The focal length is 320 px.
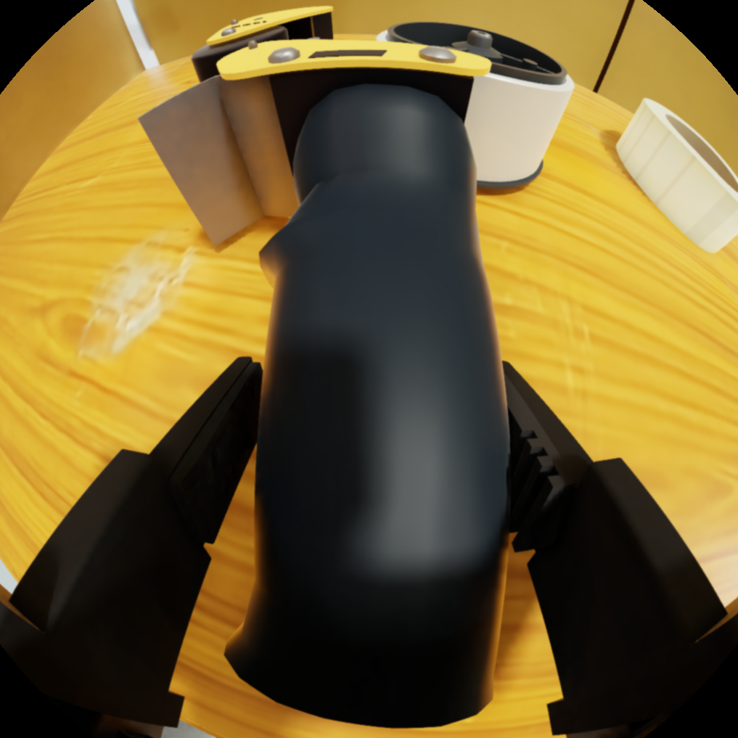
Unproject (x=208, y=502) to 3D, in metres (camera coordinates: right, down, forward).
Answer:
(-0.024, 0.020, 0.041)

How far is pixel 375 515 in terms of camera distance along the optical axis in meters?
0.04

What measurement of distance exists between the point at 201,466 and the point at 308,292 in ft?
0.10

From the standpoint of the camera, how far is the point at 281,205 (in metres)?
0.10

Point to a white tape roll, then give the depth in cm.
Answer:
[641,151], 11.3 cm

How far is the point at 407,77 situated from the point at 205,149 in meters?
0.06

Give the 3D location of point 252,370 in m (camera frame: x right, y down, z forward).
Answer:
(-0.024, 0.000, 0.063)

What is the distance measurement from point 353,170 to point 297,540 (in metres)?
0.06

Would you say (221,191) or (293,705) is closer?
(293,705)

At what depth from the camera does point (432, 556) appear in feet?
0.11

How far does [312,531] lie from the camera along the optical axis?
0.119 feet

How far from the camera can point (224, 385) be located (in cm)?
5.6

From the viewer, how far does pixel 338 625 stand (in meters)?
0.03

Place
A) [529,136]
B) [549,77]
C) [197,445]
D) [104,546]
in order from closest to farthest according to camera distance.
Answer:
[104,546]
[197,445]
[549,77]
[529,136]

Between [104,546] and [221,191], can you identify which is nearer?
[104,546]

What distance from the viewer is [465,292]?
4.6cm

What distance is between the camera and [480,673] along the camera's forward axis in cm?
3.2

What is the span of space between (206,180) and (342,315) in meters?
0.08
